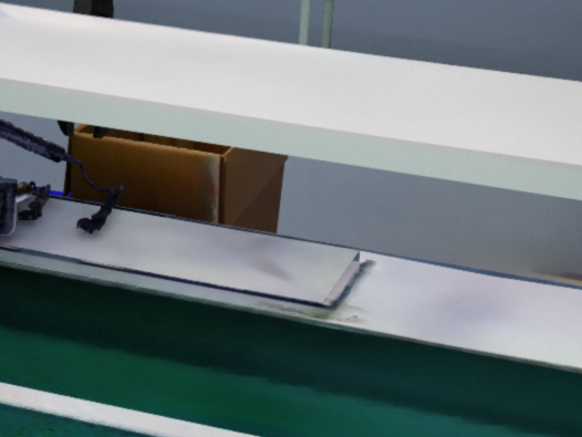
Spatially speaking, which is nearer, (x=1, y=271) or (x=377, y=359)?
(x=377, y=359)

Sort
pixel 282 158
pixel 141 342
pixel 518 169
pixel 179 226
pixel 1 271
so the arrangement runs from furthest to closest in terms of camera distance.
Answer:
pixel 282 158 > pixel 179 226 > pixel 1 271 > pixel 141 342 > pixel 518 169

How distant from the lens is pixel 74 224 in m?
2.362

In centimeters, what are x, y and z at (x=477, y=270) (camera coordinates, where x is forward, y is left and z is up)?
(228.7, -33.9, -9.4)

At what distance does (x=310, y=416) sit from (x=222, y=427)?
130 millimetres

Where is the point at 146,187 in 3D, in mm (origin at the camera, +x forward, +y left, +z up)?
(2676, 308, 66)

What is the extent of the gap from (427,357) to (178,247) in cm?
55.1

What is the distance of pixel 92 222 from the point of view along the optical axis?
7.614 feet

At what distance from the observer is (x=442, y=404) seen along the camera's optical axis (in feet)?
6.059

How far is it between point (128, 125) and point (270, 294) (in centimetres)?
60.8

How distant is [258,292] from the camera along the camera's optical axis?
2139mm

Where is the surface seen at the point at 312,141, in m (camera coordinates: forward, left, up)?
(1.545, -0.027, 0.095)

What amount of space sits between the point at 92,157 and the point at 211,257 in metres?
0.549

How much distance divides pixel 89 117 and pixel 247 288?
61.6 centimetres

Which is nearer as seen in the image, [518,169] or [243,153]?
[518,169]

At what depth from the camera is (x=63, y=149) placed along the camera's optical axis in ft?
7.980

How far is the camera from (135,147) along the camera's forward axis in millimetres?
2653

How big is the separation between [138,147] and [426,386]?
1007 mm

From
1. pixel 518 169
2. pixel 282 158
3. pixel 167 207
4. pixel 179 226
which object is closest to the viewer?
pixel 518 169

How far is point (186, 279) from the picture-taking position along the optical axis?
7.117ft

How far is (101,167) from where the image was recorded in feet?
8.824

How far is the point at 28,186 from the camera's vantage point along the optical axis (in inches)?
96.01

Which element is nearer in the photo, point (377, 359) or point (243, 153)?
point (377, 359)
